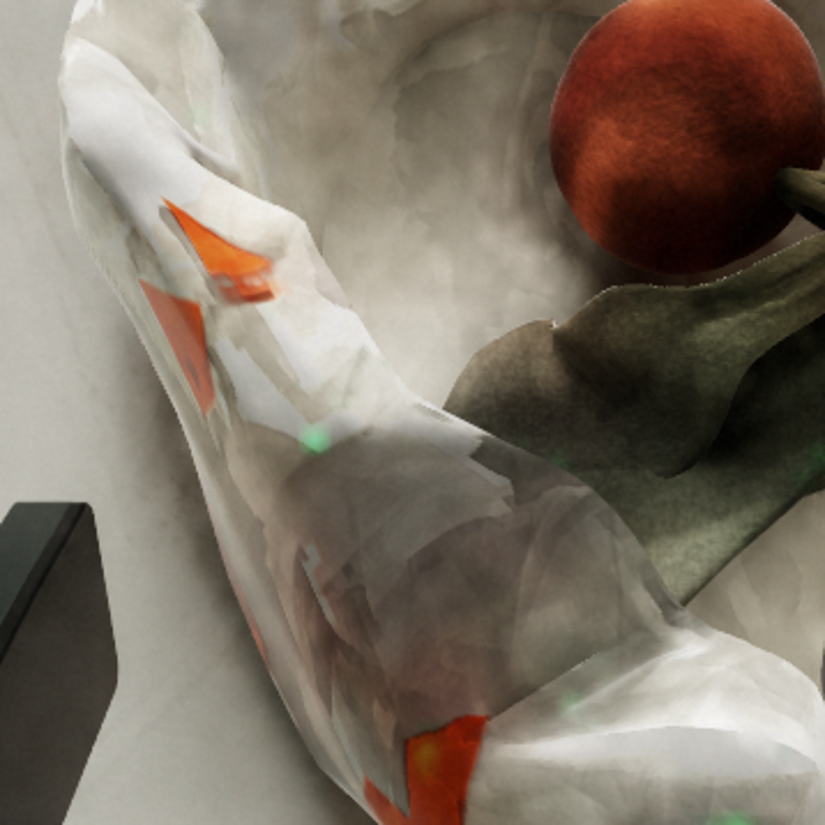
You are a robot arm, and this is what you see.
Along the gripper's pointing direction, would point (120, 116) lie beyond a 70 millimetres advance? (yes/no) Yes
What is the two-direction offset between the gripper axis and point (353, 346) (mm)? left 28, then down 46
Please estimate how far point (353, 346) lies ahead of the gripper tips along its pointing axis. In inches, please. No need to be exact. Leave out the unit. 6
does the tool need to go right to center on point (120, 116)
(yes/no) No
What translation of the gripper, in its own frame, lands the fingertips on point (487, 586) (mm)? left 1, then down 104, then forward 147
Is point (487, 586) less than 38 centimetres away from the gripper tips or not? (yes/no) Yes
